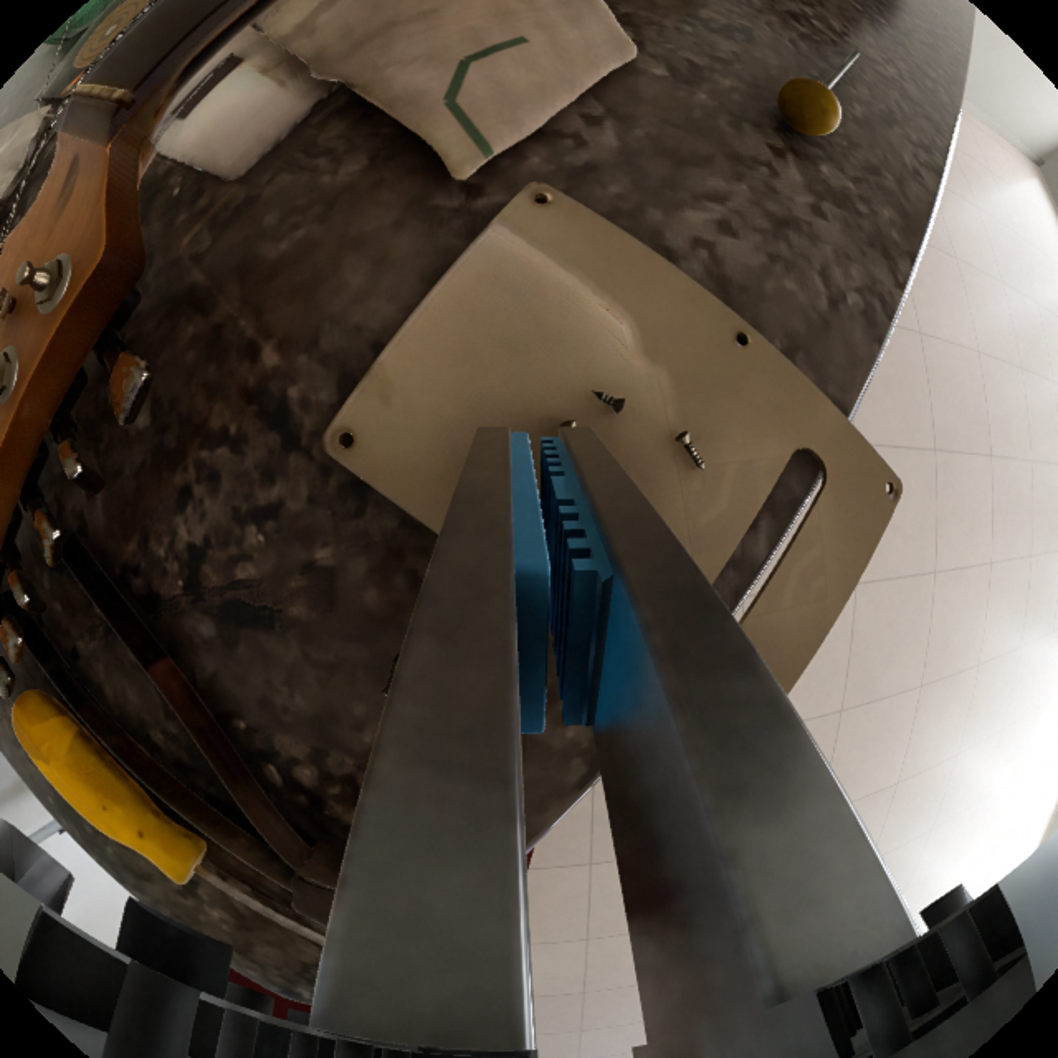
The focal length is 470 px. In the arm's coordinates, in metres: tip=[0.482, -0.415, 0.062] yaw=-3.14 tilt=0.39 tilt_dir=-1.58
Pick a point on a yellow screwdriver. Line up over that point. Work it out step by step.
Yellow screwdriver: pixel (817, 118)
Going straight down, the gripper lands at: (528, 491)
Offset right in the image ≈ 0.095 m
Offset up in the image ≈ 0.127 m
Image right, in the arm's axes = (cos(yaw), sin(yaw)) = (cos(-3.14), sin(-3.14)) = (-1.000, -0.002)
Image up, in the arm's axes = (-sin(yaw), cos(yaw)) = (0.002, -1.000)
Move = offset right × image right + offset up × image up = 0.095 × (-1.000, -0.002) + 0.127 × (0.002, -1.000) = (-0.095, -0.127) m
Target = tip + move = (0.482, -0.415) + (-0.095, -0.127) = (0.387, -0.542) m
Distance to move = √((-0.095)² + (-0.127)²) = 0.159 m
Lined up already (within 0.02 m)? 0.159 ≥ 0.02, so no
